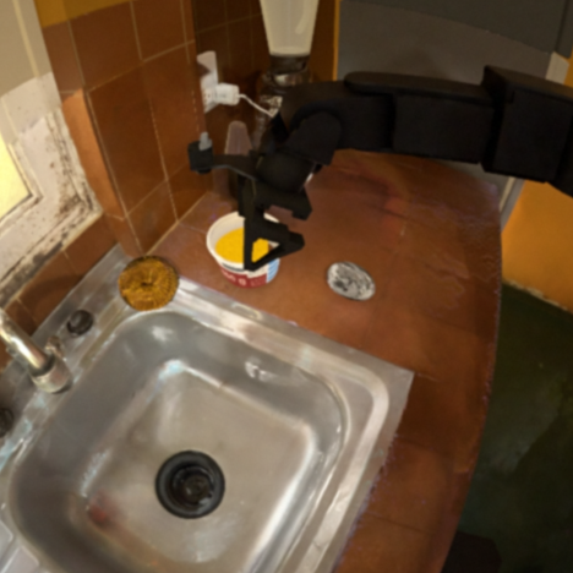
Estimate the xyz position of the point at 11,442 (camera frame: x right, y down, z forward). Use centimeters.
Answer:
(-38.2, 22.4, 35.6)

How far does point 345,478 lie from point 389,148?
0.37 m

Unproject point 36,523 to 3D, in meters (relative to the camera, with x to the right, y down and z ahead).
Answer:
(-0.342, 0.336, 0.325)

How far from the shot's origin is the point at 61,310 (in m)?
0.47

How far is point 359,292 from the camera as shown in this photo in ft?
1.70

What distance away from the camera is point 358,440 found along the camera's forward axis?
401 millimetres

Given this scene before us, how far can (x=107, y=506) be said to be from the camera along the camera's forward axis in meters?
0.44

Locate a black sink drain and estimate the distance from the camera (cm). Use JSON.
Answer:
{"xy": [183, 485], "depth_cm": 52.6}

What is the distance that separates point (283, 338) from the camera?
487 millimetres

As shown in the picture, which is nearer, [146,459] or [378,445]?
[378,445]

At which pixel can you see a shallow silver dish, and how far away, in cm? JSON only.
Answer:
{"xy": [356, 278], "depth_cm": 53.3}

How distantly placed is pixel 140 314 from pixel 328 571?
440 mm

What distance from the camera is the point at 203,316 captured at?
51.2 centimetres

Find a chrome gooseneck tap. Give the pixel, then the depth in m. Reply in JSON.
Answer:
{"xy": [47, 367], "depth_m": 0.238}

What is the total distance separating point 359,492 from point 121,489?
382mm

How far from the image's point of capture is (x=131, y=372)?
0.55 meters

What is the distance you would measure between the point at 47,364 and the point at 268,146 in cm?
28.9

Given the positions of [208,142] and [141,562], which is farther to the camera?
[141,562]

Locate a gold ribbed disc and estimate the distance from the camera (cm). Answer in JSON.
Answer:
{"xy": [147, 290], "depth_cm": 49.5}

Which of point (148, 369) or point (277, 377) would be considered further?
point (148, 369)

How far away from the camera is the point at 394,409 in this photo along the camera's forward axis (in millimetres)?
415
